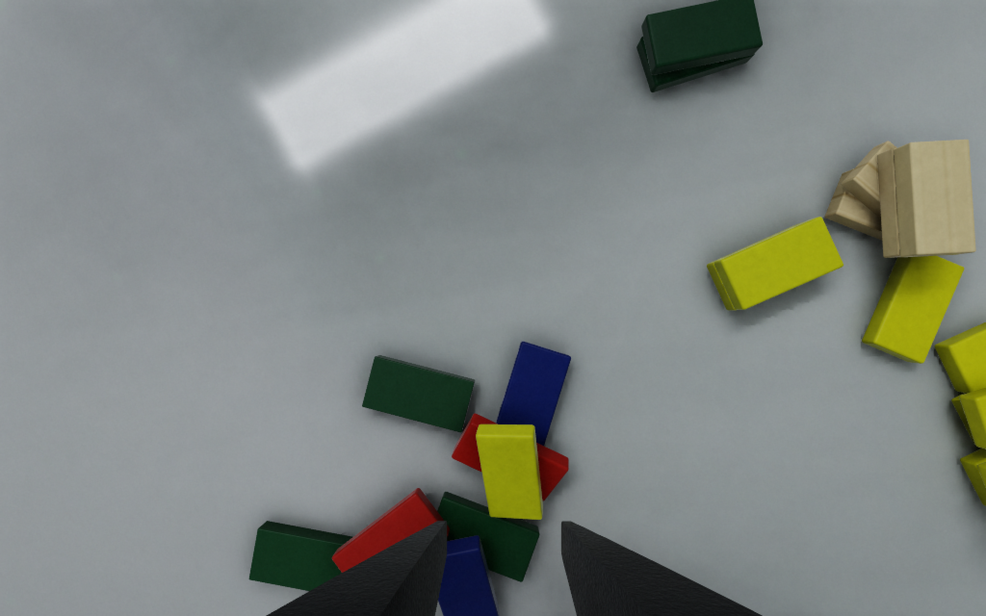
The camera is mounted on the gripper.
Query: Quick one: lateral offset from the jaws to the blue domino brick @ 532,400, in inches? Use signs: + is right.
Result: 0.5
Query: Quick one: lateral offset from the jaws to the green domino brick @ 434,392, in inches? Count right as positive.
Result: -1.1
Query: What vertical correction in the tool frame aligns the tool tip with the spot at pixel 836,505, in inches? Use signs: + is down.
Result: 0.7
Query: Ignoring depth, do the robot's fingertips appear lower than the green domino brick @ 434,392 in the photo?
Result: yes
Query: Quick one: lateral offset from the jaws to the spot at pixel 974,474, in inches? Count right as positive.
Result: 7.5
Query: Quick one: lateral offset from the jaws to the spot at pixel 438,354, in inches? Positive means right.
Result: -1.0
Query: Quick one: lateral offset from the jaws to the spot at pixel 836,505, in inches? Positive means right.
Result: 5.5
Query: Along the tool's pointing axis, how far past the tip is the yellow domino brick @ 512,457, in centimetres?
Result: 3.3
